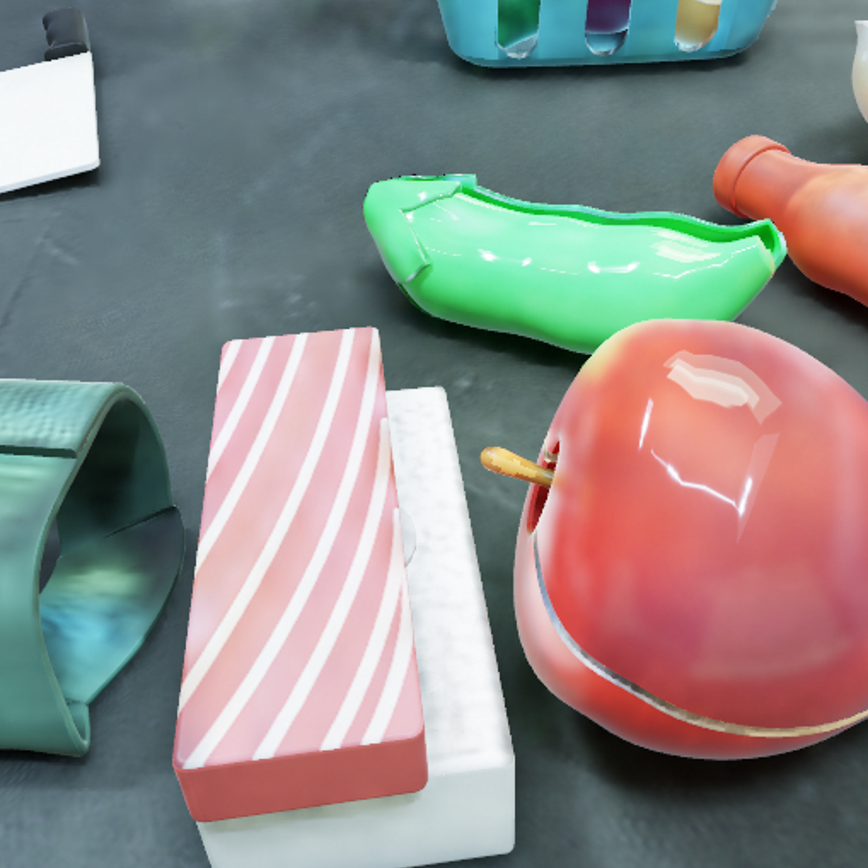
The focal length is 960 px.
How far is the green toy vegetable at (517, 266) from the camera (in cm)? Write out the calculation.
True size ~ 7.8 cm
Endpoints: (373, 240), (746, 308)
Size in the image = sqrt((746 - 373)**2 + (308 - 240)**2) = 379 px
Distance = focal length * true size / size in the image = 960 * 7.8 / 379 = 19.8 cm
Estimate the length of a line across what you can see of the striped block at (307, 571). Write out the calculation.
True size ~ 2.5 cm
Endpoints: (194, 584), (405, 560)
Size in the image = sqrt((405 - 194)**2 + (584 - 560)**2) = 212 px
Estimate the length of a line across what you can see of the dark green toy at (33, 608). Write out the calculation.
True size ~ 5.0 cm
Endpoints: (33, 380), (33, 750)
Size in the image = 750 - 380 = 370 px
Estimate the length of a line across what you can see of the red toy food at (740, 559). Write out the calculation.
True size ~ 4.4 cm
Endpoints: (659, 699), (844, 380)
Size in the image = sqrt((844 - 659)**2 + (699 - 380)**2) = 369 px
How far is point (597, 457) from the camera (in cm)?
10.8
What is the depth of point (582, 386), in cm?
12.2
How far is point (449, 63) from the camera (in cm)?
36.3
